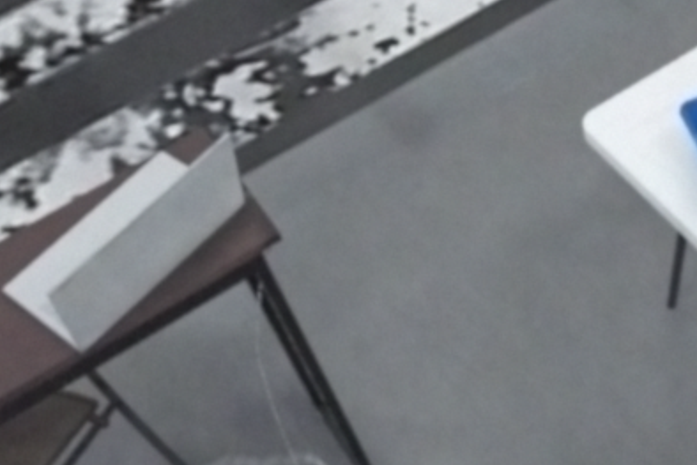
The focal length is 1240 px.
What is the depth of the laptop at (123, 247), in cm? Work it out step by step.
Physical size ≈ 44.9 cm
Edge pixels: (41, 321), (233, 149)
Size in the image = √((233 - 41)² + (321 - 149)²) = 258 px
Depth = focal length · physical size / size in the image = 1240 · 44.9 / 258 = 215.8 cm
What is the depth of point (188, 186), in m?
1.987
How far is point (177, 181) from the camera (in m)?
1.948
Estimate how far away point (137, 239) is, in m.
1.958
